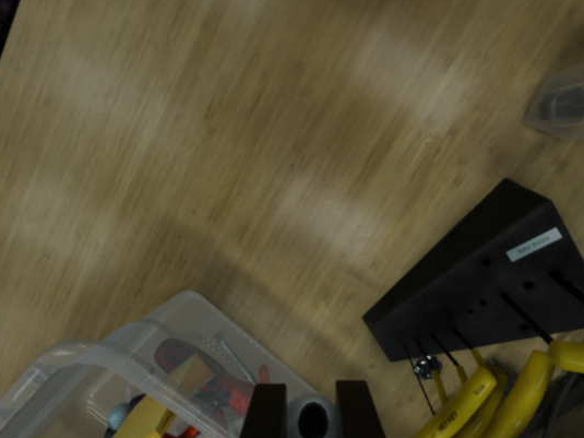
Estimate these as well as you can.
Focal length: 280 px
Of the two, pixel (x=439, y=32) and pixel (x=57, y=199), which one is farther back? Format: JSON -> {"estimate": "pixel (x=57, y=199)"}
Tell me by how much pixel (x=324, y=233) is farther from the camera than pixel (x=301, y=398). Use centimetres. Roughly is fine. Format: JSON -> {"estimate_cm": 21}
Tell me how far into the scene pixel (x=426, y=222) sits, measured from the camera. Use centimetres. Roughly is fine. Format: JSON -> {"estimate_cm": 28}
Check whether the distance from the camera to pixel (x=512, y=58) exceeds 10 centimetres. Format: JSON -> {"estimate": true}
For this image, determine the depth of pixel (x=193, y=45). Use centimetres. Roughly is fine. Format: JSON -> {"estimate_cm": 25}
